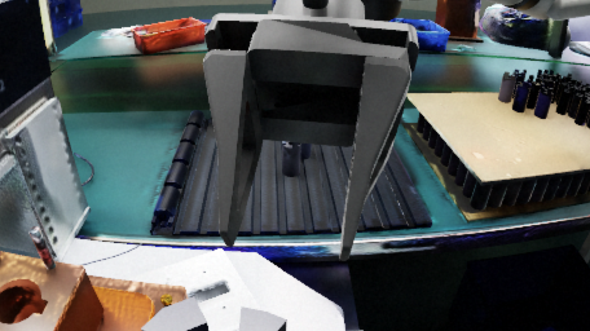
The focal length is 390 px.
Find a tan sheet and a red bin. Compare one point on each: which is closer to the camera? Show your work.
Tan sheet: pixel (463, 122), depth ≈ 60.8 cm
Red bin: pixel (152, 36), depth ≈ 119.8 cm
Comparison: 60.8 < 119.8
Answer: tan sheet
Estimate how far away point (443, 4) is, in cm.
135.8
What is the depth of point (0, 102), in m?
0.323
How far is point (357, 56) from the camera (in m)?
0.159
